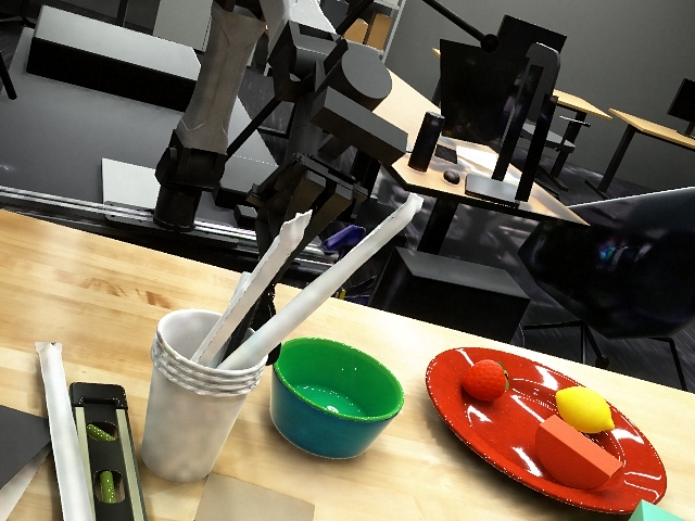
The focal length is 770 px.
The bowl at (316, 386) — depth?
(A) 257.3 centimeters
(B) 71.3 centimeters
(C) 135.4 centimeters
B
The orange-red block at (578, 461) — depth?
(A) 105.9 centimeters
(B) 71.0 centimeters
B
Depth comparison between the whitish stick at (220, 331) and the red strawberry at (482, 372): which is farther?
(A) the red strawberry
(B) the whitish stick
A
